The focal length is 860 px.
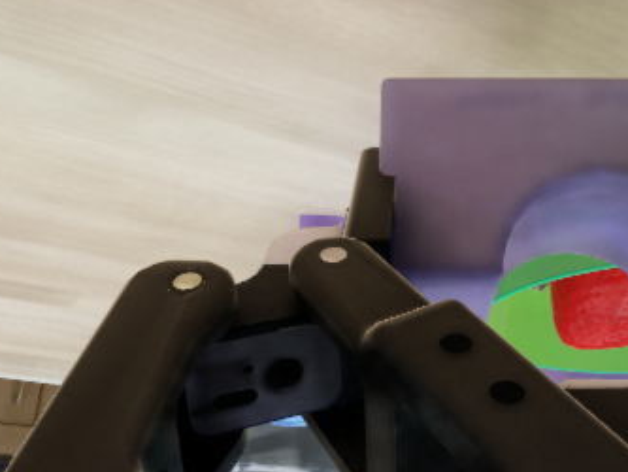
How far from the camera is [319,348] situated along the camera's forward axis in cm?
11.6

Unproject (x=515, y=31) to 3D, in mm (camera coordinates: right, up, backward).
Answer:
(49, 50, -200)

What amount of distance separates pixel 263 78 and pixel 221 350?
129mm

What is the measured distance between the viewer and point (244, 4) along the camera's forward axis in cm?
19.9

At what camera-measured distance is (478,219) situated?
0.451 feet

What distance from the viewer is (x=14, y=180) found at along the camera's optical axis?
29.8 centimetres

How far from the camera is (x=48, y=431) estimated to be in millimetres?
90

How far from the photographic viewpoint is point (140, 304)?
10.9 cm

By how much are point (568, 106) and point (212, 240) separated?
0.707 ft

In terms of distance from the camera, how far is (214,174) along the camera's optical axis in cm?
28.6

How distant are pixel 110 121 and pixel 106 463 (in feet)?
0.604

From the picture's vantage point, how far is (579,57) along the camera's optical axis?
0.685 ft

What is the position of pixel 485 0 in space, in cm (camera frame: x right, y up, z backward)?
(4.0, 5.4, -19.0)

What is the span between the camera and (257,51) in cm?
21.7

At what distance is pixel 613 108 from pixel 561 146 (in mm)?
12

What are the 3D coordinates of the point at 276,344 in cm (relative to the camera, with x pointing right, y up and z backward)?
(-0.4, -1.4, -11.4)

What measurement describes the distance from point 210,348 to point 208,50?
12.6 cm
